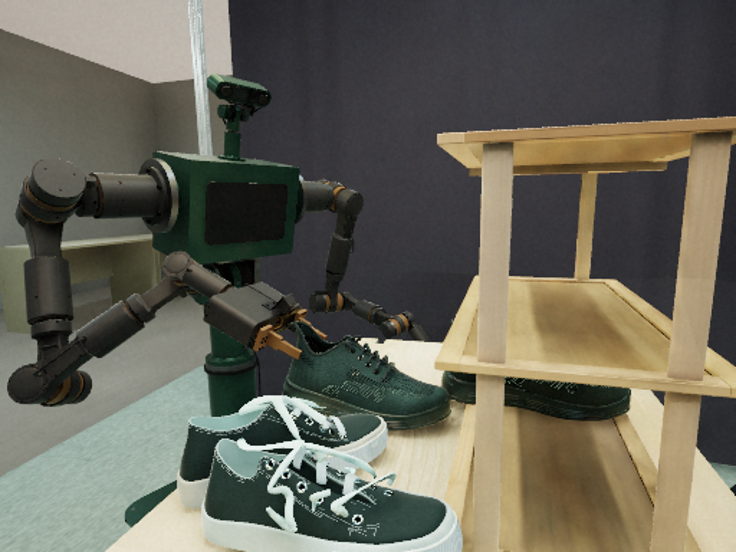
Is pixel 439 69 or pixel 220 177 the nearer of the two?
pixel 220 177

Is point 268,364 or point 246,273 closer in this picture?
point 246,273

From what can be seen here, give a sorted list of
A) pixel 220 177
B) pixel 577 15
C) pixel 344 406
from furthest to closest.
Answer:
pixel 577 15 > pixel 220 177 > pixel 344 406

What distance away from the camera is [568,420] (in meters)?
0.631

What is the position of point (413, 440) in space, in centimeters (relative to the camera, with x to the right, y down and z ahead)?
(6.0, 22.0, 59.7)

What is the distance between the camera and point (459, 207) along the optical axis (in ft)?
6.653

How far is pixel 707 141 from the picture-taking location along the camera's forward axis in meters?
0.290

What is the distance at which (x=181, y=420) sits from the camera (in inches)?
93.05

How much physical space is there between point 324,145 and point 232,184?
117.4cm

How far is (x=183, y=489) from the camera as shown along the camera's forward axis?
1.526ft

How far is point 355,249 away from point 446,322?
561mm

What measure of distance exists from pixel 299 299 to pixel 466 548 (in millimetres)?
1970

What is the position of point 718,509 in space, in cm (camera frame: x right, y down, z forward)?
(35.4, 23.6, 45.3)

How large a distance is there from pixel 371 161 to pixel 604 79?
39.79 inches

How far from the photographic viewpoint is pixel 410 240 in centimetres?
211.2

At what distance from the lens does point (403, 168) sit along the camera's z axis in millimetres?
2072

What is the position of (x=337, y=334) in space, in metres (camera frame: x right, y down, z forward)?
(-0.158, 0.298, 2.290)

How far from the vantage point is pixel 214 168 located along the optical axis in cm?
101.9

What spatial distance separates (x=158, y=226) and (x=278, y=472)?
2.651 feet

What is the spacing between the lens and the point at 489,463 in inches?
14.54

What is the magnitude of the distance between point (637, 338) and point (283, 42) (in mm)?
2163

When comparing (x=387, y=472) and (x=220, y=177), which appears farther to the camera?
(x=220, y=177)

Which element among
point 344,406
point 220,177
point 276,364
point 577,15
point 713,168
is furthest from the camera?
point 276,364
